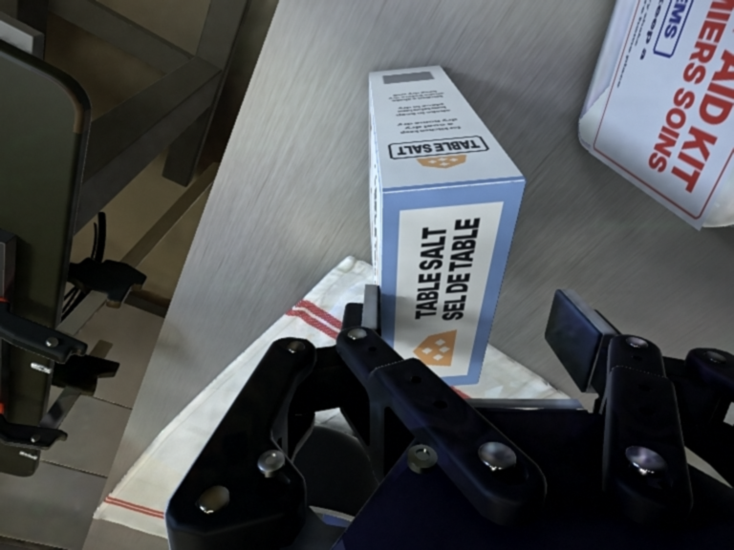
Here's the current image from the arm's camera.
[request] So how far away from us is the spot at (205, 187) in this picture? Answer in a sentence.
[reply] Looking through the camera, the spot at (205, 187) is about 573mm away.
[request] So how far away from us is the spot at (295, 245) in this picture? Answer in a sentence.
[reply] Looking through the camera, the spot at (295, 245) is about 347mm away.
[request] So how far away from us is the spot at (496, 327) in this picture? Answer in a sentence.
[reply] Looking through the camera, the spot at (496, 327) is about 397mm away.
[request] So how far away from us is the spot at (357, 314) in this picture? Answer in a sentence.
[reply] Looking through the camera, the spot at (357, 314) is about 143mm away.
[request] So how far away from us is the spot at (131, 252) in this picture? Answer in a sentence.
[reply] Looking through the camera, the spot at (131, 252) is about 434mm away.
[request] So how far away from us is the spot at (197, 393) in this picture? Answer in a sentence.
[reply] Looking through the camera, the spot at (197, 393) is about 472mm away.
